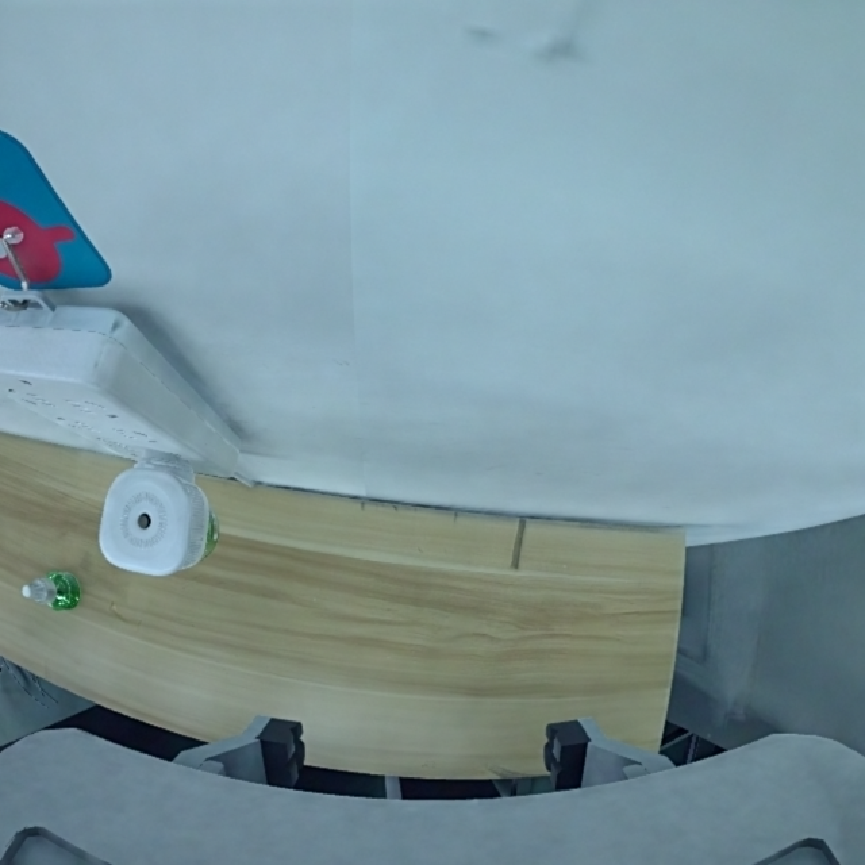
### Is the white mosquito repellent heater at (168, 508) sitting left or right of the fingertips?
left

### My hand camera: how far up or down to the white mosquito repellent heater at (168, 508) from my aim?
up by 6.9 cm

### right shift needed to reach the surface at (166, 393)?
no

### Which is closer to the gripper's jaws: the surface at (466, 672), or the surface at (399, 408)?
the surface at (399, 408)

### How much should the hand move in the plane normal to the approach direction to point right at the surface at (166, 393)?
left by 10.7 cm and up by 12.0 cm

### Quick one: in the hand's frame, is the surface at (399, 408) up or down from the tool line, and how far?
up by 12.1 cm

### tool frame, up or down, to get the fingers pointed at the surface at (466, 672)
down

